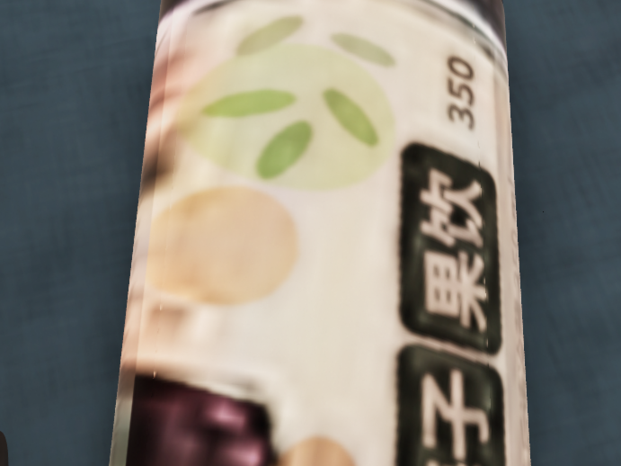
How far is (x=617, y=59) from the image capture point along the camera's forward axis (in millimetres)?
238

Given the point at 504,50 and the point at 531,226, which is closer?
the point at 504,50

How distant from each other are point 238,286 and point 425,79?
45 millimetres

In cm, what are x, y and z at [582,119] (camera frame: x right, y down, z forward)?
(6.1, -2.5, 23.2)

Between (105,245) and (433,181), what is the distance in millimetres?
89

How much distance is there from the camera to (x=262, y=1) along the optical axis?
0.167 m

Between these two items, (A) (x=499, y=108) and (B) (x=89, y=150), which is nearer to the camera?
(A) (x=499, y=108)

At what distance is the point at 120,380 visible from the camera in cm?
16.3

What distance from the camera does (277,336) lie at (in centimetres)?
14.3

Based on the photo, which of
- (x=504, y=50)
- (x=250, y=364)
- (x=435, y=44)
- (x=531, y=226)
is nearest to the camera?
(x=250, y=364)

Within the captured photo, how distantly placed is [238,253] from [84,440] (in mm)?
73

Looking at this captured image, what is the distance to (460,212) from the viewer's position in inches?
6.20

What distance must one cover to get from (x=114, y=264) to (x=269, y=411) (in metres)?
0.089

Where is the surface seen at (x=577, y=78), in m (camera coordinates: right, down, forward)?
(0.061, -0.035, 0.236)

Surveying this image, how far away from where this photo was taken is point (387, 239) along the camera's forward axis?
150mm

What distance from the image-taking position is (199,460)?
0.460 ft

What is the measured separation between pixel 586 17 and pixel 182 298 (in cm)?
13.7

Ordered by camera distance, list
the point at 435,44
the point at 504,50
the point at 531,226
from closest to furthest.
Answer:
the point at 435,44
the point at 504,50
the point at 531,226

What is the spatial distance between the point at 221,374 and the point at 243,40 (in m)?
0.055

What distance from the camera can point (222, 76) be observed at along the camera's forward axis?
6.49 inches

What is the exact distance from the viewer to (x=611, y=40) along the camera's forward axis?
0.241 metres

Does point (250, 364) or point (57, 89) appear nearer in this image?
point (250, 364)

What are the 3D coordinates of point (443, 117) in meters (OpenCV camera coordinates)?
(0.021, -0.018, 0.162)
